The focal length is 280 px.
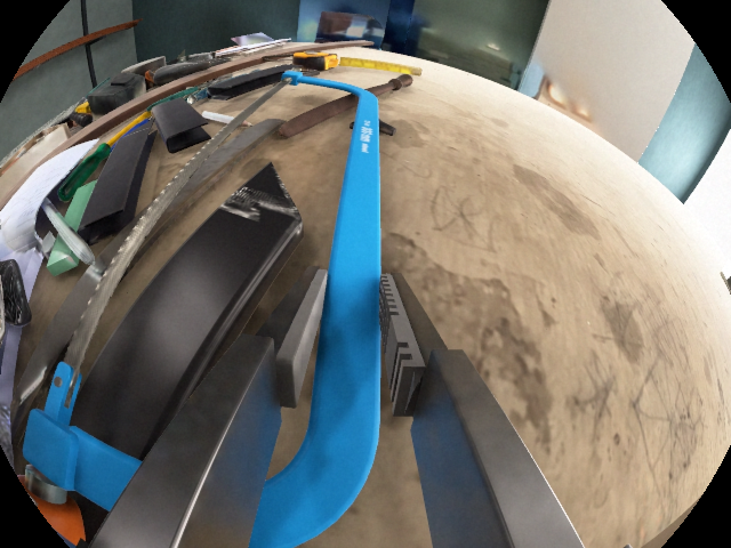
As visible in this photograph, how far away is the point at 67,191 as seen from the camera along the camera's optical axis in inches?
4.70

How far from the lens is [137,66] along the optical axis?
0.284 m

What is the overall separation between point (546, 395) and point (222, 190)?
8.15 inches

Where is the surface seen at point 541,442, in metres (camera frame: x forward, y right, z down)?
(0.085, 0.074, 0.070)

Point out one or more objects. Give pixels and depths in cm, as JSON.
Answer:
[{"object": "blue hacksaw", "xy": [353, 433], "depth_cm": 6.3}, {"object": "orange tape measure", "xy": [323, 64], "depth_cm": 36.3}]

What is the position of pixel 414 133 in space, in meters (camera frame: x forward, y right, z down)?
(0.240, 0.046, -0.135)

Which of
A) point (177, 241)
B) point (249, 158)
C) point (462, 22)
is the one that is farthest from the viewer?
point (462, 22)

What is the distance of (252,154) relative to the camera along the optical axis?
0.179 meters

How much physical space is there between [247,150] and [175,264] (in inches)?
4.62

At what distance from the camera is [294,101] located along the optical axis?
263mm

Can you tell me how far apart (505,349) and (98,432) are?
162 millimetres

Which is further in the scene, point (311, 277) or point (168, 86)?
point (168, 86)

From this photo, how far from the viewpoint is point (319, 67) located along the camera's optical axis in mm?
363

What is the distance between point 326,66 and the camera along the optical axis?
14.60 inches

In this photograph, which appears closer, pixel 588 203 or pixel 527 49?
pixel 588 203

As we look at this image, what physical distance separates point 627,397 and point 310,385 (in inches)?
6.86

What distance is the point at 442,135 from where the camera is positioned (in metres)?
0.250

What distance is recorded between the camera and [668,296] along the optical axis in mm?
166
